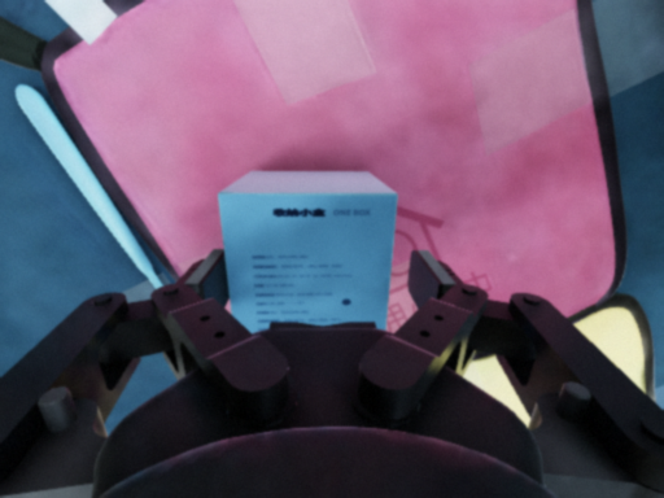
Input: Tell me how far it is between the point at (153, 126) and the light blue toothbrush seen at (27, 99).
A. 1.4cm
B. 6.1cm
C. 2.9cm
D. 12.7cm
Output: B.
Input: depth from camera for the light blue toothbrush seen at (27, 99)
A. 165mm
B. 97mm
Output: A.
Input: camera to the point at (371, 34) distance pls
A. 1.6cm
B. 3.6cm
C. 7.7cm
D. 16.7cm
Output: D.
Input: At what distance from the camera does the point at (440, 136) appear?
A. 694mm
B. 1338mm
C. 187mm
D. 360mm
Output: C.
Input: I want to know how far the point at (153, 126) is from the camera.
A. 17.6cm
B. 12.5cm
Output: A.
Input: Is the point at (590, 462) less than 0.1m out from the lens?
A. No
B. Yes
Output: B.
